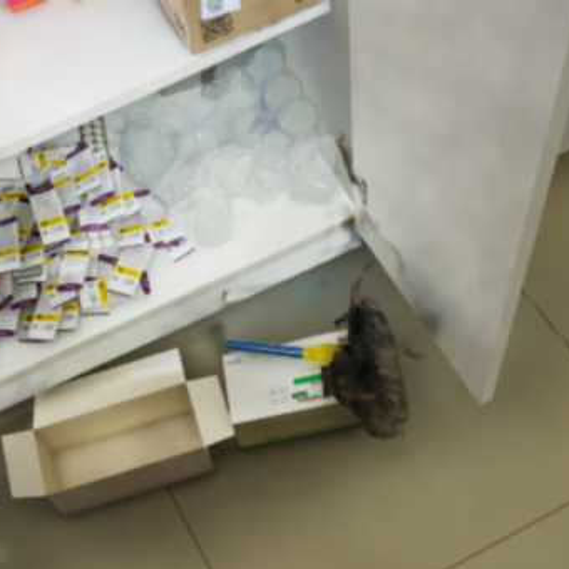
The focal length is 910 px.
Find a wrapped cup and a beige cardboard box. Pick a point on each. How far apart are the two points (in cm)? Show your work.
Wrapped cup: at (181, 112), depth: about 133.6 cm
Beige cardboard box: at (82, 434), depth: about 134.4 cm
Offset in the image plane: about 49.3 cm
Depth offset = 134.4 - 133.6 = 0.8 cm
Distance = sqrt(offset in the image plane^2 + depth offset^2) = sqrt(49.3^2 + 0.8^2) = 49.3 cm
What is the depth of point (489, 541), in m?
1.201
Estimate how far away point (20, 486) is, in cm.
125.2
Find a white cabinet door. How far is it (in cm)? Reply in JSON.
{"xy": [494, 131], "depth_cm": 79.1}
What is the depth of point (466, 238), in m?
0.955
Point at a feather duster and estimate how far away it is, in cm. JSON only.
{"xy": [370, 395], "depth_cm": 117.5}
